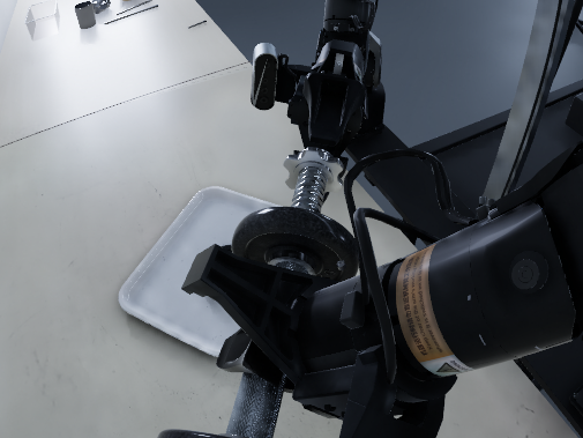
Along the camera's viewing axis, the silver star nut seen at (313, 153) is 35.5cm out.
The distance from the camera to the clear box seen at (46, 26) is 120.2cm.
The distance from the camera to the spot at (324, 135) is 34.5cm.
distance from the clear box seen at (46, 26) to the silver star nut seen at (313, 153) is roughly 131.6cm
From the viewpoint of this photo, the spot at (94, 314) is 57.5cm away.
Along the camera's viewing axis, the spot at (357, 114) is 41.8cm out.
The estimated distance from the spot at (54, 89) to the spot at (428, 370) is 112.9cm.
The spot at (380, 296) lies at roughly 14.5cm from the camera.
